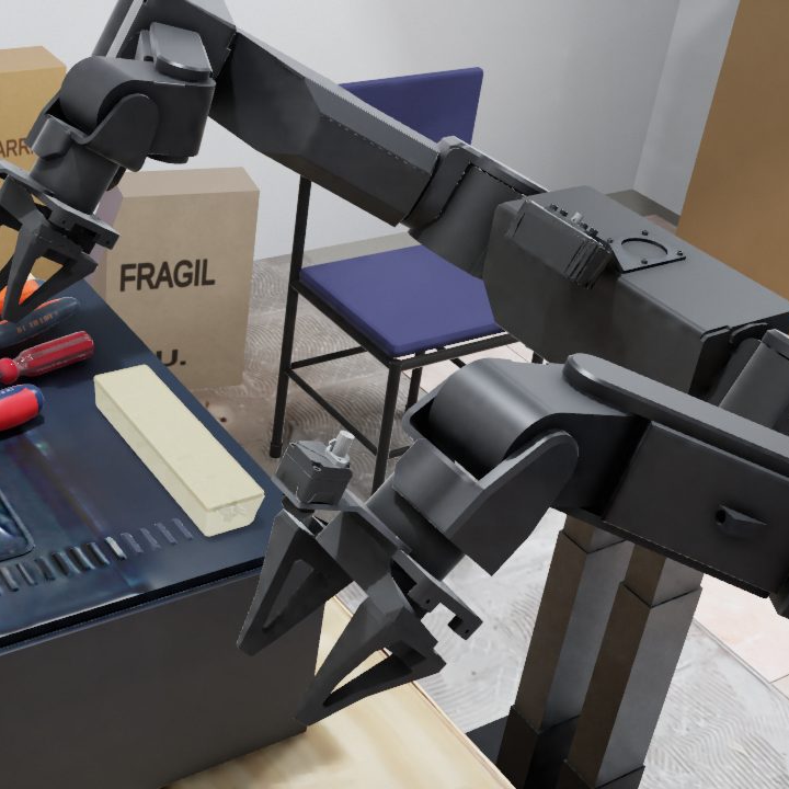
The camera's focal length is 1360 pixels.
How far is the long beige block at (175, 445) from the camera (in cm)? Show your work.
Actual span: about 5.1 cm
Opposite edges: (149, 468), (202, 424)
Apparent span = sqrt((202 - 149)^2 + (468 - 424)^2) = 69 px
Distance from the camera = focal length * actual span / apparent span = 1360 * 5.1 / 69 = 100.5 cm
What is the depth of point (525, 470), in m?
0.68
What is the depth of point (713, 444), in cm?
71.3
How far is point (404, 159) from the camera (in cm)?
129.4
